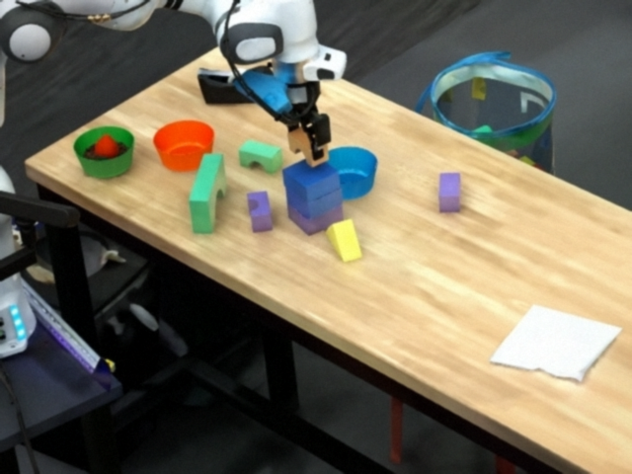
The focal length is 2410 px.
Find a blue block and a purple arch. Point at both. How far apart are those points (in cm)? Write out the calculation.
Blue block: at (320, 180), depth ≈ 438.5 cm
Purple arch: at (257, 206), depth ≈ 448.6 cm
Offset across the image ≈ 12.7 cm
Depth offset = 448.6 - 438.5 = 10.1 cm
Straight-line distance = √(offset across the image² + depth offset²) = √(12.7² + 10.1²) = 16.2 cm
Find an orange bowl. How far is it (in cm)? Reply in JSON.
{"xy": [189, 140], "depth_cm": 471.2}
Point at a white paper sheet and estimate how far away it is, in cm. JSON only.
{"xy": [543, 336], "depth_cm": 414.3}
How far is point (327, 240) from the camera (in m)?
4.42
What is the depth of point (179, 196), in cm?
457.9
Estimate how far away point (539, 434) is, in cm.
394.4
